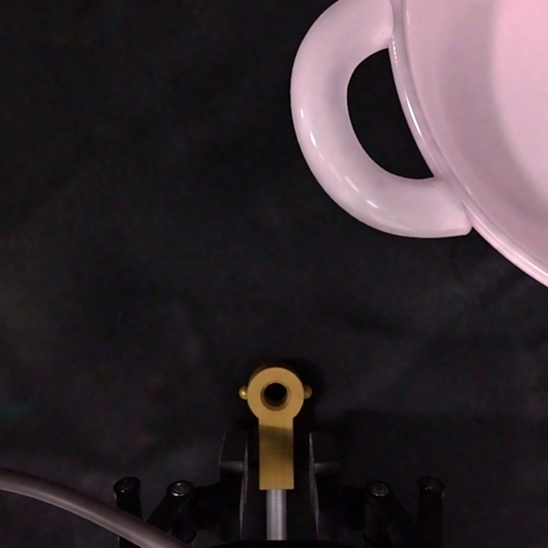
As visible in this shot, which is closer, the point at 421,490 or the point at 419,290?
the point at 421,490

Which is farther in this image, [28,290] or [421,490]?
[28,290]

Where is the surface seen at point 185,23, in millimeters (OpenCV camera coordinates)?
(-31, -88, 175)

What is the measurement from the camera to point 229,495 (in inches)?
5.62

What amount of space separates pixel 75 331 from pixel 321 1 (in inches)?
5.80

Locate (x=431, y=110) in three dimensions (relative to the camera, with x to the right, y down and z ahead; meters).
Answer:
(0.046, -0.048, 0.146)

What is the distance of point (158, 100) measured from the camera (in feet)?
0.580

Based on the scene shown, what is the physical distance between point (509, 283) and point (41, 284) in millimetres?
171

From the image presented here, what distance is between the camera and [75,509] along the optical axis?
0.083 meters

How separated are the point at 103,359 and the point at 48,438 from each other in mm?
37

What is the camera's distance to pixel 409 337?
0.183 m

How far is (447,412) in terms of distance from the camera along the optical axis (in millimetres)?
185

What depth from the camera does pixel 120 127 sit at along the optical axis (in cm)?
17.7

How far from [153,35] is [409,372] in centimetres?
15.2

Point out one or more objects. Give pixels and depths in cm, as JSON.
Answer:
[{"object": "piston", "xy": [276, 463], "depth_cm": 17.3}]

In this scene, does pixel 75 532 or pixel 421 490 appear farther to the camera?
pixel 75 532

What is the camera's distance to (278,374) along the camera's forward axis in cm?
17.2

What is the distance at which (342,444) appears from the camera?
0.185 m
